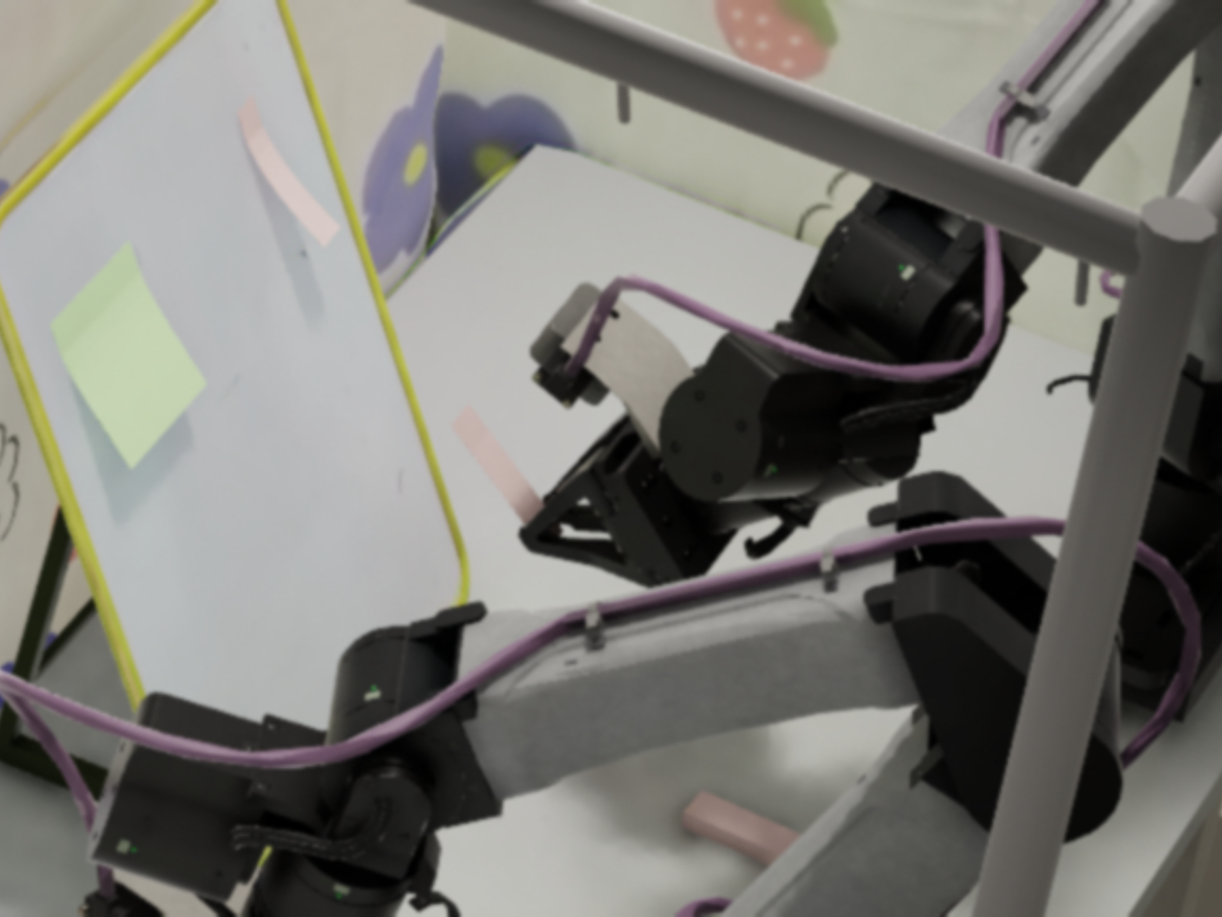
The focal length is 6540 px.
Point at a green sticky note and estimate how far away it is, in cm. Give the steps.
Position in the image: (151, 387)
Edges: (87, 285), (166, 430)
Span in pixels = sqrt((166 - 87)**2 + (430 - 285)**2) = 165 px
True span ~ 7.5 cm
Distance from the camera = focal length * true span / span in pixels = 6540 * 7.5 / 165 = 297.3 cm
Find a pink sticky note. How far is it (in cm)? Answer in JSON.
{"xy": [499, 461], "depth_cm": 304.0}
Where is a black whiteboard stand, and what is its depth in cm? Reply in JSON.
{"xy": [62, 550], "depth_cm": 294.8}
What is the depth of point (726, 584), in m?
2.525
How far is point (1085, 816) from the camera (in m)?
2.521
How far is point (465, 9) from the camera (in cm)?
203.8
